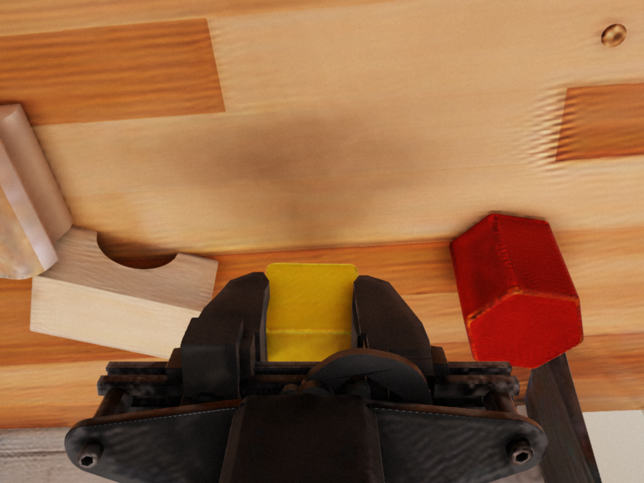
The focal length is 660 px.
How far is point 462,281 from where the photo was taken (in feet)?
0.760

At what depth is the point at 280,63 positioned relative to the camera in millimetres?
205

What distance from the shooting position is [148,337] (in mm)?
244

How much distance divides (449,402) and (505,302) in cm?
6.3

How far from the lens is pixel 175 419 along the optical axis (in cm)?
13.8

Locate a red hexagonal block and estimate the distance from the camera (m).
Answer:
[527, 261], 0.222 m

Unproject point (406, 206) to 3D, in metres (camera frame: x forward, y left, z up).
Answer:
(0.241, -0.031, 0.013)

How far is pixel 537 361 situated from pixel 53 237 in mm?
176

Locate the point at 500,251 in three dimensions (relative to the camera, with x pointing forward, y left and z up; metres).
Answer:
(0.225, -0.061, -0.003)

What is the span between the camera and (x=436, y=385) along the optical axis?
156 mm

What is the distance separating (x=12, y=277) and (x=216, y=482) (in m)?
0.120

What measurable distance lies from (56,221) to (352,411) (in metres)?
0.148

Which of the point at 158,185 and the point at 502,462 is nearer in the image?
the point at 502,462

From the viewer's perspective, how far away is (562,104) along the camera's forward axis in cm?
21.4

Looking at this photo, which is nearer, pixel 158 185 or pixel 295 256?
pixel 158 185

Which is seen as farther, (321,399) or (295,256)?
(295,256)

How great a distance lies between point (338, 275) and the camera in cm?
20.3

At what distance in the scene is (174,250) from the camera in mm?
255
